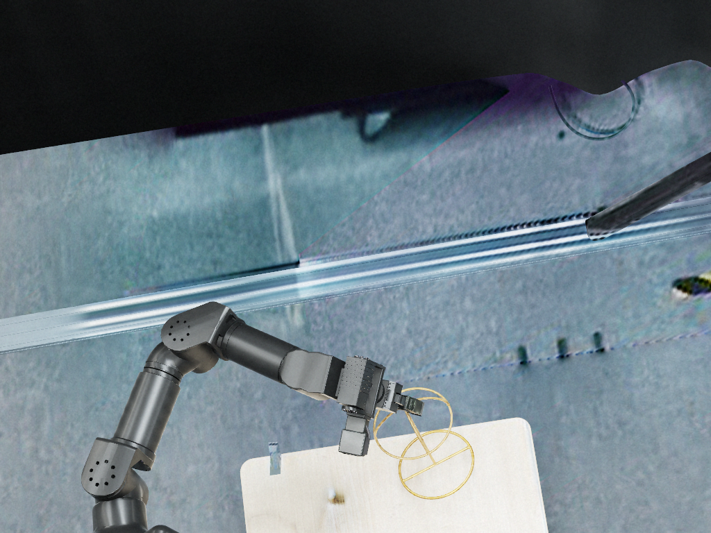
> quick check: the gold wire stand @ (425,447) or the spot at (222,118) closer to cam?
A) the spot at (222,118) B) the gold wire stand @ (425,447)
B
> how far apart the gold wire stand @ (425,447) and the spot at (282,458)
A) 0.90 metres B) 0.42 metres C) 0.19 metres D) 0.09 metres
B
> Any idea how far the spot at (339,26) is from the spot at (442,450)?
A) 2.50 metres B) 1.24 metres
B
